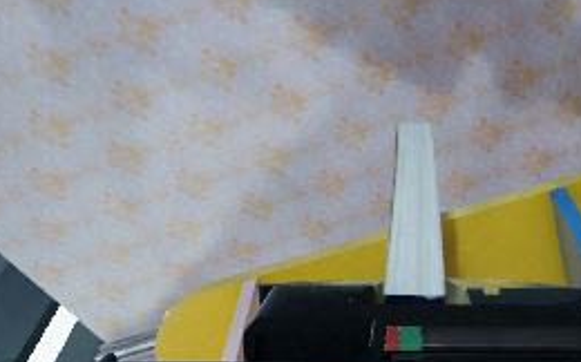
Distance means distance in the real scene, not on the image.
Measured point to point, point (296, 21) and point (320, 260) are 34 centimetres apart.
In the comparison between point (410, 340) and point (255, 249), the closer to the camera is point (410, 340).
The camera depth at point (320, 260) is 42 centimetres.
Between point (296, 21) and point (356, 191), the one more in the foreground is point (296, 21).
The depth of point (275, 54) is 67 centimetres.
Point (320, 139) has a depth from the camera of 73 centimetres.
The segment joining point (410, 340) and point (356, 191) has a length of 70 centimetres.
